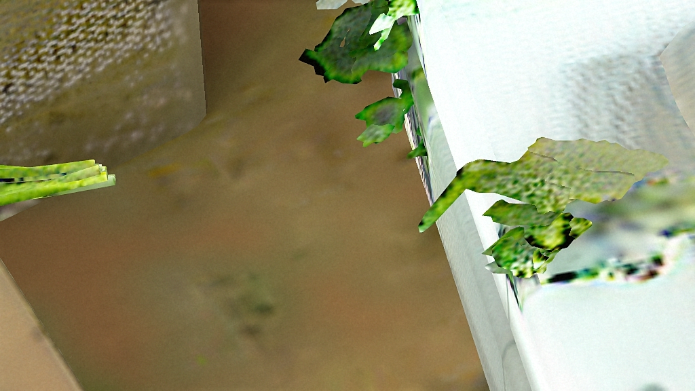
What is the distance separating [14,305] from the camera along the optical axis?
85.9 cm

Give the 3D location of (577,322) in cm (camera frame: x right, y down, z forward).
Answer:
(6.8, 3.8, 73.0)

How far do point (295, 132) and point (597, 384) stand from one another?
4.741 ft

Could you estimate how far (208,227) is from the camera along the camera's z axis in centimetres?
207.1

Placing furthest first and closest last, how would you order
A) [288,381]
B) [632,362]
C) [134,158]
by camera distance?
[134,158] > [288,381] > [632,362]

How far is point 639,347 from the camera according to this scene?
0.721m

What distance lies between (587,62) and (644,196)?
68mm

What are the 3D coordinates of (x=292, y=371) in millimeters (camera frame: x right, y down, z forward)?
(-43, 137, 1932)

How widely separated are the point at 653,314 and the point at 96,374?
126.6 cm

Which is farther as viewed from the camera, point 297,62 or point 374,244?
point 297,62

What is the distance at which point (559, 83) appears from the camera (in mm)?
812

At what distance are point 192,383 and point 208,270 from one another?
127 millimetres

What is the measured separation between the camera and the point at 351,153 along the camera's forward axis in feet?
6.945

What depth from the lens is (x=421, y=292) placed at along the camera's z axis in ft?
6.490

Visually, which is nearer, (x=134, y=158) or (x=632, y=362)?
(x=632, y=362)

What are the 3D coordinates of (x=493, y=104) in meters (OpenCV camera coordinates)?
(0.047, -0.029, 0.806)

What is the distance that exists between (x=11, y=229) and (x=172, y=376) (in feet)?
0.798

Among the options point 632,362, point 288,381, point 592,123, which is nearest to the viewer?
point 632,362

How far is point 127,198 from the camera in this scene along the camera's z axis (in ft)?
6.932

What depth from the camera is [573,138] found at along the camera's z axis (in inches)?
31.16

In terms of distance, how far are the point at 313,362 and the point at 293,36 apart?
0.416 m

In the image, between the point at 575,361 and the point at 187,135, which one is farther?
the point at 187,135

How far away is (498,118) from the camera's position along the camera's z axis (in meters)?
0.801
